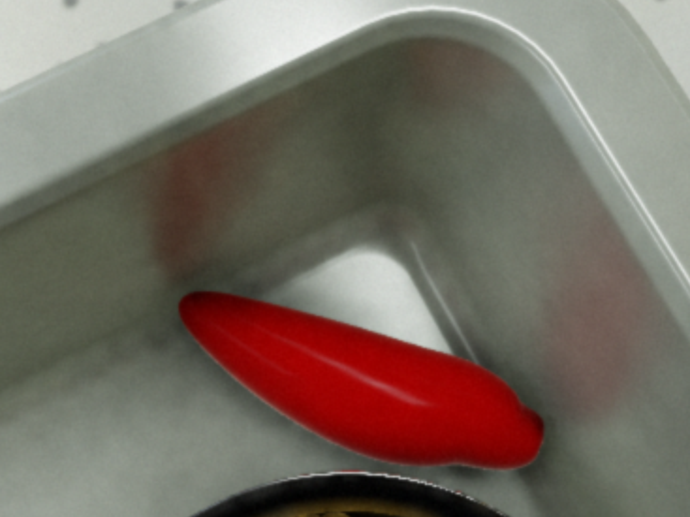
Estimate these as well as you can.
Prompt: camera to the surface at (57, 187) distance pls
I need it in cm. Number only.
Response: 8.9

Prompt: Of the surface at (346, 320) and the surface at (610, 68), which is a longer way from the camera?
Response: surface at (346, 320)

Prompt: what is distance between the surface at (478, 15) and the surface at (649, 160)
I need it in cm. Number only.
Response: 3.1

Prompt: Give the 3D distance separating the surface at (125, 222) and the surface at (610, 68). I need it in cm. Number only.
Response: 7.6

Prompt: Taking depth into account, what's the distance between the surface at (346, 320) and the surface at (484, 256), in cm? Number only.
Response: 3.8

